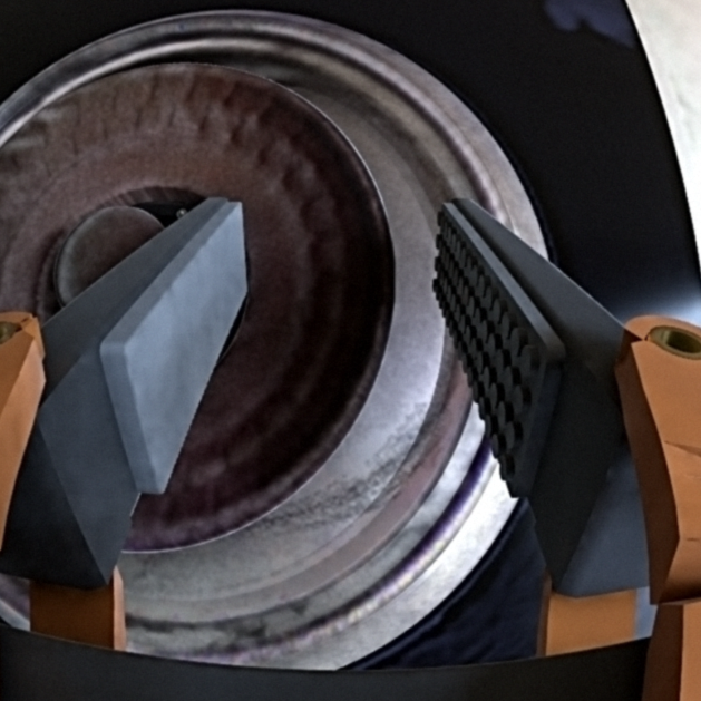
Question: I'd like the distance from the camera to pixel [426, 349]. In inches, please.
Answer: 5.3

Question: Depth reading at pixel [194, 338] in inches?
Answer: 2.8

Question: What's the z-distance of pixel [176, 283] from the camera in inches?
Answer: 2.5

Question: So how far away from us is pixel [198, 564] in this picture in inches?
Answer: 4.9

